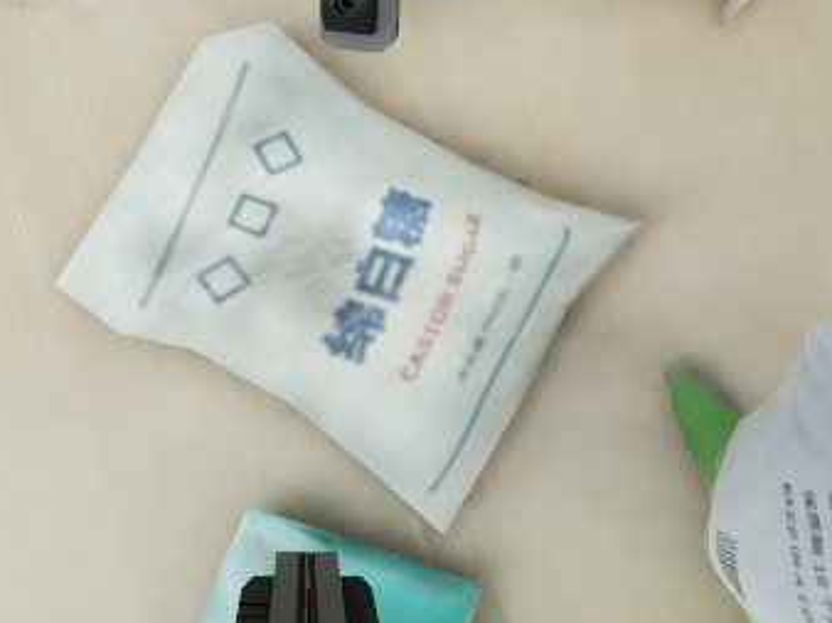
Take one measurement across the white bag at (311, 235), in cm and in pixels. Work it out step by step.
Actual size ≈ 17.9 cm
Opposite edges: (148, 133), (533, 373)
Size in pixels = sqrt((533 - 148)^2 + (373 - 133)^2) = 454 px
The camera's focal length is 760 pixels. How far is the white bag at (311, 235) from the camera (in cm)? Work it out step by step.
Depth = focal length * actual size / size in pixels = 760 * 17.9 / 454 = 30.0 cm
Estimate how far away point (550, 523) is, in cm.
29.5
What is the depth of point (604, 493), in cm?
29.4
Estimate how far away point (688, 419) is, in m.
0.29
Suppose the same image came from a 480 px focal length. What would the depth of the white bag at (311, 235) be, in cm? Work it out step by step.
Depth = focal length * actual size / size in pixels = 480 * 17.9 / 454 = 18.9 cm
